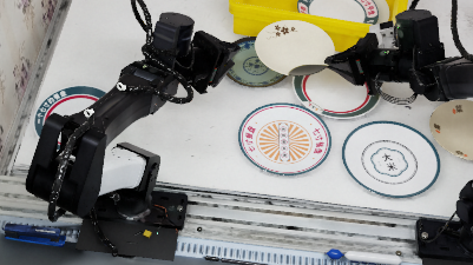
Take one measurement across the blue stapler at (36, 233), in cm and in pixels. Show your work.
Actual size ≈ 11.4 cm
Edge pixels: (3, 229), (65, 238)
Apparent size = √((65 − 3)² + (238 − 229)²) = 63 px
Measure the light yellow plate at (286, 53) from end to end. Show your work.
Actual size ≈ 15.5 cm
Edge pixels: (254, 48), (334, 48)
Apparent size = 334 − 254 = 80 px
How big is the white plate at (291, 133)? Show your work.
Actual size ≈ 18.3 cm
Edge pixels: (238, 138), (331, 138)
Apparent size = 331 − 238 = 93 px
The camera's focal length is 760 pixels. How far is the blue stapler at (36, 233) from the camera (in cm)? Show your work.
Distance from the camera = focal length × actual size / apparent size = 760 × 11.4 / 63 = 137.5 cm
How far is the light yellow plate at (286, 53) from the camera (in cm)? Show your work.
Distance from the camera = focal length × actual size / apparent size = 760 × 15.5 / 80 = 147.2 cm
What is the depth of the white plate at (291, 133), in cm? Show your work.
Distance from the camera = focal length × actual size / apparent size = 760 × 18.3 / 93 = 149.5 cm
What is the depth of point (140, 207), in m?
1.38
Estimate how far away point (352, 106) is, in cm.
156.2
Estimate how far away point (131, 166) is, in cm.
127.0
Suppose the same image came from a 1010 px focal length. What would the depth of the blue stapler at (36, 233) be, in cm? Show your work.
Distance from the camera = focal length × actual size / apparent size = 1010 × 11.4 / 63 = 182.8 cm
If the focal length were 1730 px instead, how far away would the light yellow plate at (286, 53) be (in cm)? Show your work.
Distance from the camera = focal length × actual size / apparent size = 1730 × 15.5 / 80 = 335.2 cm
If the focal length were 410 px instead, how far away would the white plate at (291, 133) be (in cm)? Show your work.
Distance from the camera = focal length × actual size / apparent size = 410 × 18.3 / 93 = 80.7 cm
